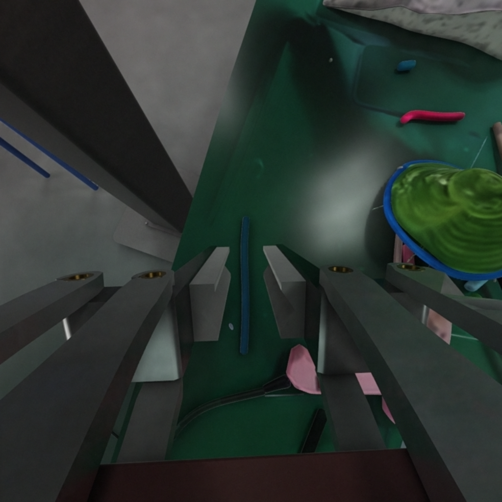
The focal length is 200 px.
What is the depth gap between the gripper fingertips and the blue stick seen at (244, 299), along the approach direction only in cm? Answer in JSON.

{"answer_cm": 4.1}

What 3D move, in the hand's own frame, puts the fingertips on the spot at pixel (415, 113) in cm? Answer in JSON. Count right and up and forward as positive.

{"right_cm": 17.2, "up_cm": 12.6, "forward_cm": 10.5}

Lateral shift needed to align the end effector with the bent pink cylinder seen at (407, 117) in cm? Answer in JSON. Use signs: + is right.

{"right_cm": 16.2}

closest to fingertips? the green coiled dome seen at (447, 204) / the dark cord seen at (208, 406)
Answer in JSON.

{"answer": "dark cord"}

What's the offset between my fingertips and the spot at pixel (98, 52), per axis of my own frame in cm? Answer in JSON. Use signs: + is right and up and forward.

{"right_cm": -22.1, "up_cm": 26.4, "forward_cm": 25.2}

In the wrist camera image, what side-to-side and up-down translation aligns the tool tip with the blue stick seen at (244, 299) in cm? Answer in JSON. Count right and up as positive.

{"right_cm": -0.1, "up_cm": -4.3}

